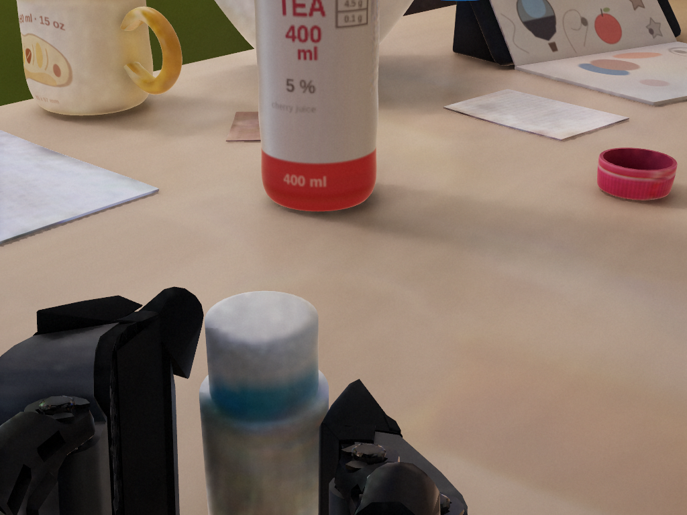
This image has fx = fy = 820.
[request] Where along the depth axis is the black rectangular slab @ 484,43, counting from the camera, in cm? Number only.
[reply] 76.1
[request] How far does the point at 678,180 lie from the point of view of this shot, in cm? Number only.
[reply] 47.6
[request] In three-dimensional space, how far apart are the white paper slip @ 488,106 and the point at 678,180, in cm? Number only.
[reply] 17.9
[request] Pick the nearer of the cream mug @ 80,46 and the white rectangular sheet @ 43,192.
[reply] white rectangular sheet
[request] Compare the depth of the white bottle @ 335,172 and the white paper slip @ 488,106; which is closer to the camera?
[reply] white bottle
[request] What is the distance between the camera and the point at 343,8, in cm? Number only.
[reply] 38.6
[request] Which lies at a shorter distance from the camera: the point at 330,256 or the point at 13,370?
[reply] point at 13,370
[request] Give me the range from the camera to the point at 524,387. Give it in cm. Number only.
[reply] 28.6
